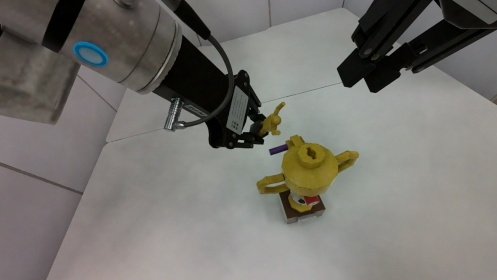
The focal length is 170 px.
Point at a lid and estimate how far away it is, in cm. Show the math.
Position in the image: (295, 166)
Edges: (283, 154), (335, 177)
Size in pixels = sqrt((335 - 283)^2 + (177 - 154)^2) = 57 px
Physical size: about 7.3 cm
Distance = focal length * physical size / size in pixels = 170 * 7.3 / 57 = 21.8 cm
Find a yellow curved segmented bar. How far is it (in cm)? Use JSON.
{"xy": [270, 179], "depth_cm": 23.6}
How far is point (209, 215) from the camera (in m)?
0.418
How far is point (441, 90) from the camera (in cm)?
50.3
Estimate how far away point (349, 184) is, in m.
0.398
